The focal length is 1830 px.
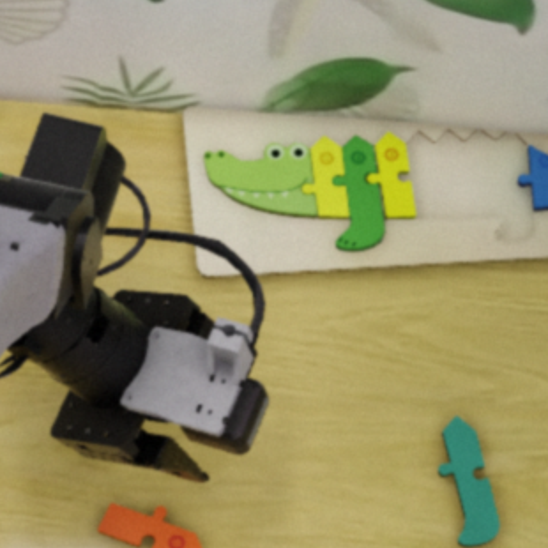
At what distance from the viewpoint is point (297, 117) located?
1.301 metres

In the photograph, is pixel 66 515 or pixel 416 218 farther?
pixel 416 218

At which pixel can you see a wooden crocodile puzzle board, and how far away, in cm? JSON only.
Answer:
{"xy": [471, 179], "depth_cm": 128.8}

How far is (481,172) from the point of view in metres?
1.290

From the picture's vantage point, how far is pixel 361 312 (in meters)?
1.246

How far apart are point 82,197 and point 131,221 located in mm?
311

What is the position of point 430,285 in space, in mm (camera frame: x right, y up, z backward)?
(108, -8, -1256)

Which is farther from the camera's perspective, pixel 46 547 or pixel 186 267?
pixel 186 267

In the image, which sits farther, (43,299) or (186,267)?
(186,267)

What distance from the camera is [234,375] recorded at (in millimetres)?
1036

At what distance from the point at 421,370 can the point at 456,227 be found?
109 mm

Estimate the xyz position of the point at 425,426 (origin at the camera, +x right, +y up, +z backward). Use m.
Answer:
(0.100, -0.102, -1.213)

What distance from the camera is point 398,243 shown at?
1262mm

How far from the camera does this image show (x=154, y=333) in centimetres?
107.8

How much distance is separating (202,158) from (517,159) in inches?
8.76

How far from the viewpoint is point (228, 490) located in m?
1.191

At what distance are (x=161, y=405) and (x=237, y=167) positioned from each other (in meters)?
0.283

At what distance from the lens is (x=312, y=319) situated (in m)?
1.243
